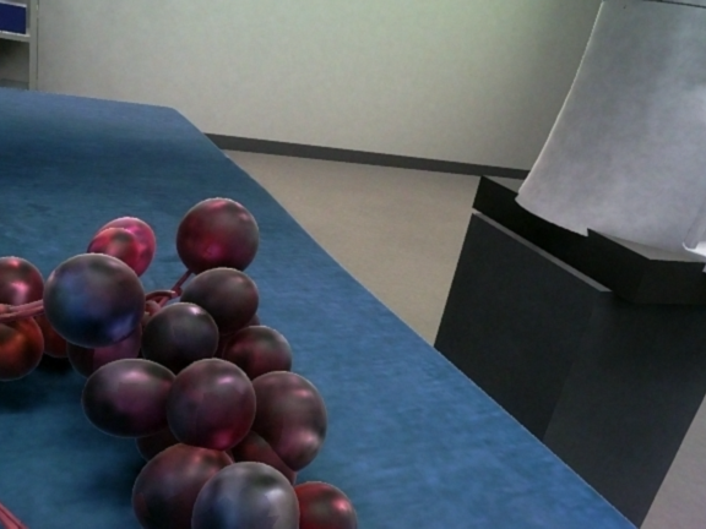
Between the surface at (169, 224) and the surface at (405, 414), which is at greater depth?
=> the surface at (169, 224)
Which sits further from the lens, the surface at (104, 205) or the surface at (622, 120)?
=> the surface at (622, 120)
Who's farther from the camera here, the surface at (104, 524) or the surface at (503, 474)?
=> the surface at (503, 474)
What's the camera depth reading for the surface at (612, 58)? Measure in millimetres.
=> ~379 millimeters
What is the distance between the surface at (503, 474) and the surface at (405, 414), measured point to point? Measure in millimetres.
=> ~35 millimeters
The surface at (622, 120) and the surface at (104, 205): distance? Measure in millimetres.
=> ~306 millimeters
